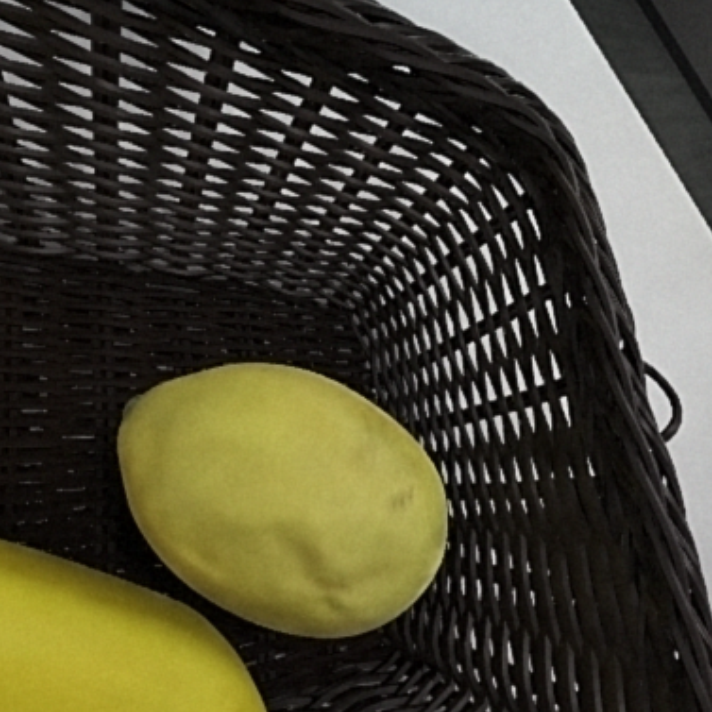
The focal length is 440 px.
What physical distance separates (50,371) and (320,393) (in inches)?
3.26

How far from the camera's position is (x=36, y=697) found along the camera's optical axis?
78 millimetres

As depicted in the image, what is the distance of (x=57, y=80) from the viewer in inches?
4.25

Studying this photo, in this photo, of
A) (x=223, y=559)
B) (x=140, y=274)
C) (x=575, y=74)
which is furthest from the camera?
(x=575, y=74)

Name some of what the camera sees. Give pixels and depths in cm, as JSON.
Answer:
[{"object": "pale yellow oval fruit", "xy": [206, 473], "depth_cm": 8.6}]

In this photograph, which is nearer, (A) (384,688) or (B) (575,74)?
(A) (384,688)

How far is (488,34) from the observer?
1.105ft

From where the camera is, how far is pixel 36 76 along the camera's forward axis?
0.347 ft

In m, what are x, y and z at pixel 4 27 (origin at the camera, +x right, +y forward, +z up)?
(-0.119, 0.177, 0.112)

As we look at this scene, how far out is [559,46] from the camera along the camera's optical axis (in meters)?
0.39

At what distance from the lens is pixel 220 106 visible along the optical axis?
0.12 meters

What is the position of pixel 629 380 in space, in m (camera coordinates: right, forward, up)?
(0.065, 0.097, -0.006)

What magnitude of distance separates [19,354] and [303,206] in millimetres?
88

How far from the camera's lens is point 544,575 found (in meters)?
0.11

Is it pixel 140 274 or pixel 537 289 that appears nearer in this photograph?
pixel 537 289

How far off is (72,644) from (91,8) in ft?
0.39

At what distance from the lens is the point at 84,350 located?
13.6cm

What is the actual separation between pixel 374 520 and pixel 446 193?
0.321 feet
